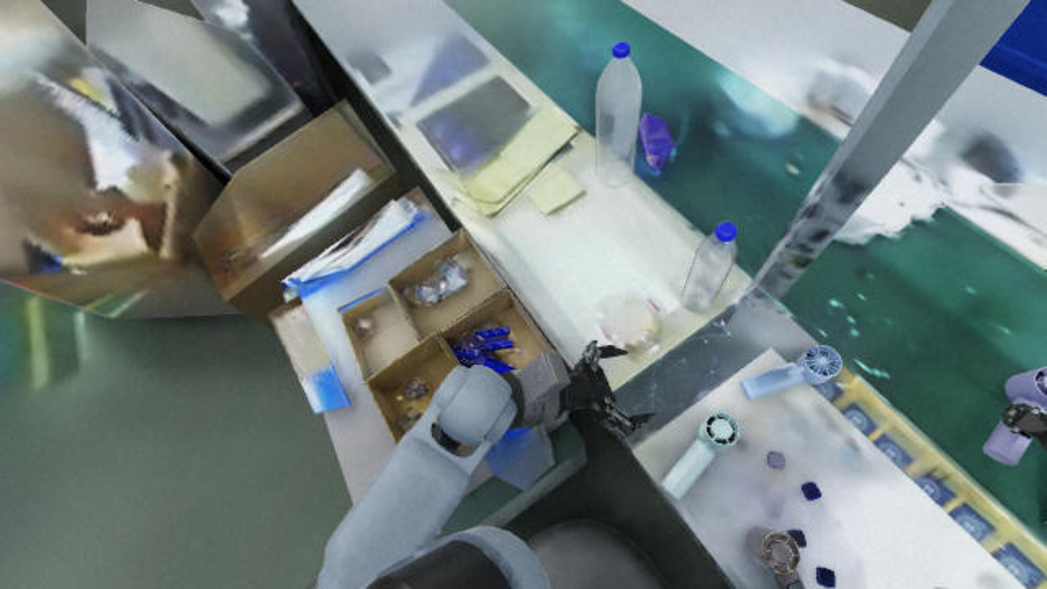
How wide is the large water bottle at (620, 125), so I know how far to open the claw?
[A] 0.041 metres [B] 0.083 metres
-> B
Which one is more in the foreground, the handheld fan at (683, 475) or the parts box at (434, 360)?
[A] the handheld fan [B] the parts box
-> A
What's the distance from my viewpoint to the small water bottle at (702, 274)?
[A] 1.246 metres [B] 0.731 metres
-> B
